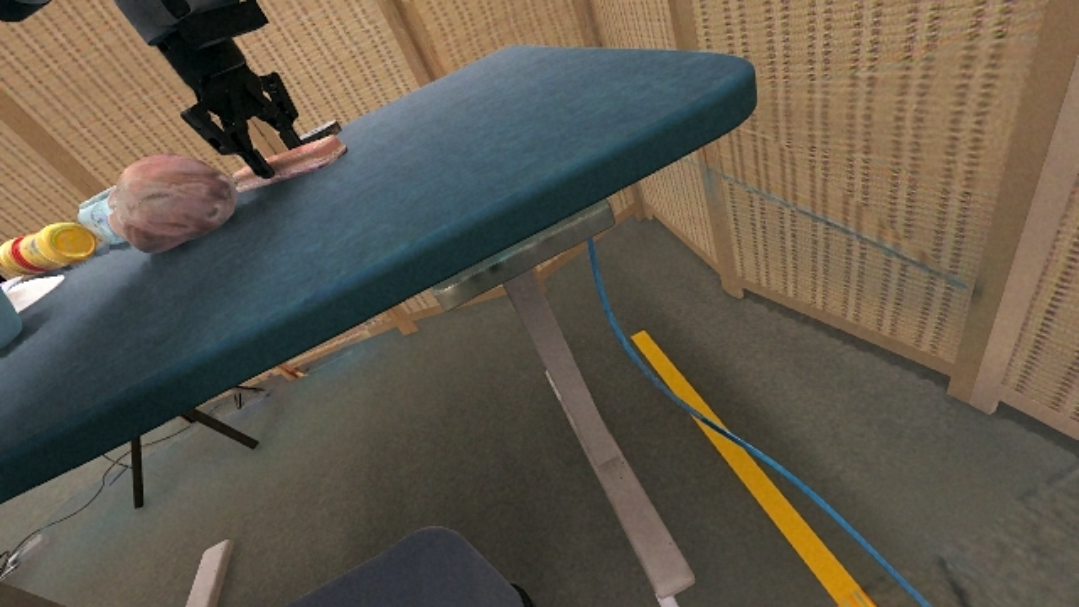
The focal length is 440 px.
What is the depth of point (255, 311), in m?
0.265
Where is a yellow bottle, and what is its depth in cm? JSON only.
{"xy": [36, 247], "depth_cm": 67.1}
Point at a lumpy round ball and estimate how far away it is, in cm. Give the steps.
Position in the image: (169, 193)
Edges: (152, 156), (186, 241)
Apparent size = sqrt((186 - 152)**2 + (241 - 156)**2) = 92 px
True size ~ 9.7 cm
Distance = focal length * true size / apparent size = 440 * 9.7 / 92 = 46.4 cm
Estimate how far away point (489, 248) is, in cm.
26.4
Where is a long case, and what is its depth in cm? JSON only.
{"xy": [317, 147], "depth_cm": 54.7}
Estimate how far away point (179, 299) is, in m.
0.342
